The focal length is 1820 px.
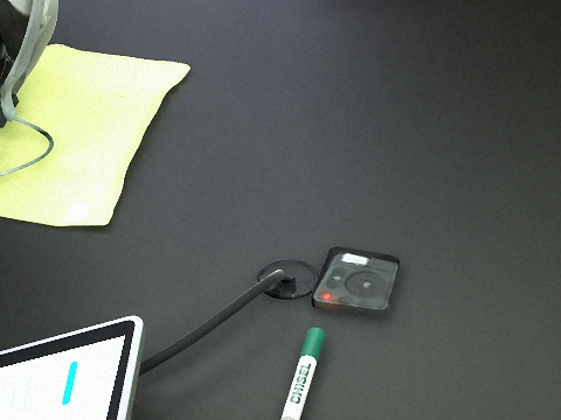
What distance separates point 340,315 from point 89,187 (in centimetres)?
33.1

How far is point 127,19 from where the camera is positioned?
2.171 meters

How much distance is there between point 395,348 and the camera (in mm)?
1694

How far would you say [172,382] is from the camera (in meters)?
1.664

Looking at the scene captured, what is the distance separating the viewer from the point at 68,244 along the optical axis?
6.002 ft

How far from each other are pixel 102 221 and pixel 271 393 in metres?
0.304

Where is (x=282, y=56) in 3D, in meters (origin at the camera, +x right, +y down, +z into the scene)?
(0.002, -0.177, 2.098)

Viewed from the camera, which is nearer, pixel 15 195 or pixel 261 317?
pixel 261 317

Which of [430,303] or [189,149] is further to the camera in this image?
[189,149]

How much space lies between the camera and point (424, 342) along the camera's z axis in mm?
1699

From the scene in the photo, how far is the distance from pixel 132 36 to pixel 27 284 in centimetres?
45.8

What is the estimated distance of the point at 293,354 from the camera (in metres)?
1.691

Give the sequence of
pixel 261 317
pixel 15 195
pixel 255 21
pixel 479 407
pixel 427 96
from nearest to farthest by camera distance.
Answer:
pixel 479 407 < pixel 261 317 < pixel 15 195 < pixel 427 96 < pixel 255 21

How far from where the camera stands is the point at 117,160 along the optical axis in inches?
76.25

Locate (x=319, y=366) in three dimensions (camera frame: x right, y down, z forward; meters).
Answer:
(0.036, 0.145, 1.676)

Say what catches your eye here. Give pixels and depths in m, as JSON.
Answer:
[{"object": "black cable", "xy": [167, 354], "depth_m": 1.632}, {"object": "green marker", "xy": [302, 383], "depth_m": 1.635}]

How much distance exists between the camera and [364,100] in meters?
2.022

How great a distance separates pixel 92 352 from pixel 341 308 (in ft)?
0.871
